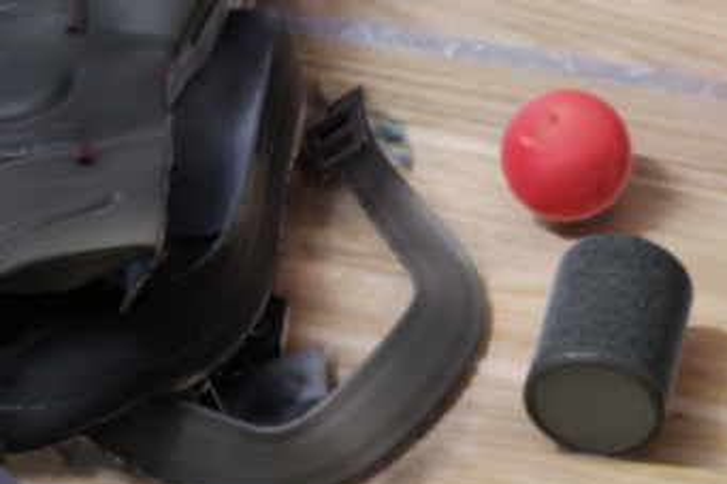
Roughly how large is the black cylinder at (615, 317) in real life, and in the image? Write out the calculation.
Real size ≈ 12.3 cm
Edges: (582, 453), (636, 236)
Apparent size = sqrt((636 - 582)^2 + (453 - 236)^2) = 224 px
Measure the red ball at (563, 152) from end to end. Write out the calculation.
Real size ≈ 7.6 cm
Edges: (518, 106), (611, 200)
Apparent size = sqrt((611 - 518)^2 + (200 - 106)^2) = 132 px
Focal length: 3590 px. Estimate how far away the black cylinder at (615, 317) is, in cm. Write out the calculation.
Distance from the camera = focal length * real size / apparent size = 3590 * 12.3 / 224 = 197.1 cm
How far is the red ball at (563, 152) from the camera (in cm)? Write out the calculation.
Distance from the camera = focal length * real size / apparent size = 3590 * 7.6 / 132 = 206.7 cm
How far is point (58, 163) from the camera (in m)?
1.927
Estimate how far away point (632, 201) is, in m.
2.114
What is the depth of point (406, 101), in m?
2.180
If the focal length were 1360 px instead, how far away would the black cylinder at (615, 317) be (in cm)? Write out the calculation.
Distance from the camera = focal length * real size / apparent size = 1360 * 12.3 / 224 = 74.7 cm
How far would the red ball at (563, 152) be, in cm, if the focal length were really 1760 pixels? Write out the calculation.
Distance from the camera = focal length * real size / apparent size = 1760 * 7.6 / 132 = 101.3 cm
